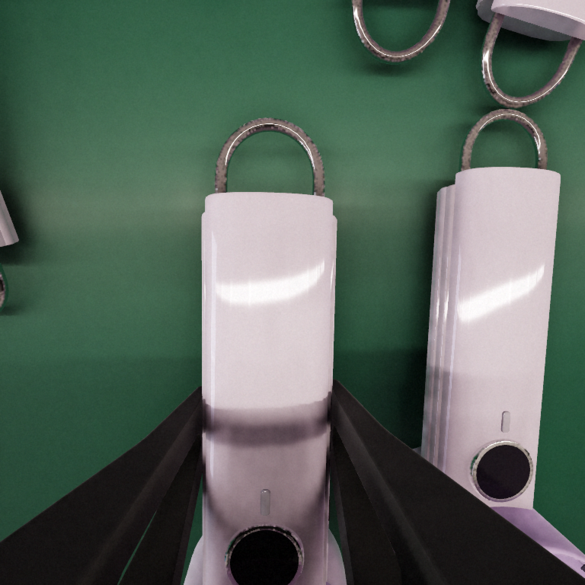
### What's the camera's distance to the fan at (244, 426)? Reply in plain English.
Roughly 0.088m.

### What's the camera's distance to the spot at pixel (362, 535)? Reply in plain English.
Roughly 0.083m.

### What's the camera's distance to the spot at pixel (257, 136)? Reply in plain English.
Roughly 0.121m.

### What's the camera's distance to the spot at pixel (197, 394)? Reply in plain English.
Roughly 0.099m.

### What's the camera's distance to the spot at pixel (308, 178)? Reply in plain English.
Roughly 0.125m.

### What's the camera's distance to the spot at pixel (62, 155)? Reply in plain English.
Roughly 0.120m.

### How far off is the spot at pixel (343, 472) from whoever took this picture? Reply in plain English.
Roughly 0.092m from the viewpoint.

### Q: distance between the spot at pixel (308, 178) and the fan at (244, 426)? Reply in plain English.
Around 0.090m.

